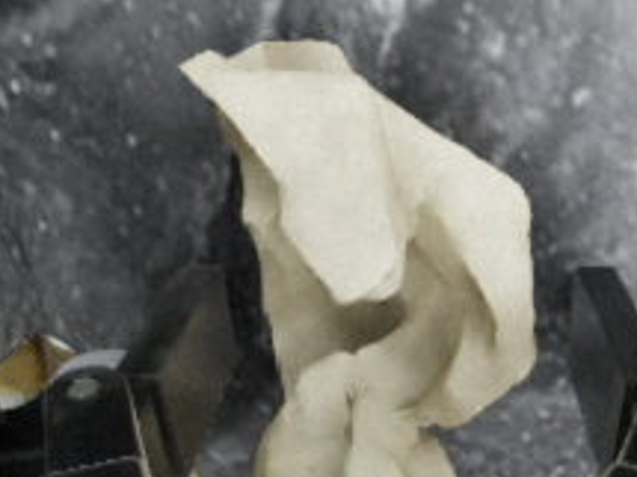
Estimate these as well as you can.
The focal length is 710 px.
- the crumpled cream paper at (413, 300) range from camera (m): 0.113
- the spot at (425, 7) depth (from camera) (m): 0.113
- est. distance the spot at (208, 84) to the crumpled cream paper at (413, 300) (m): 0.048
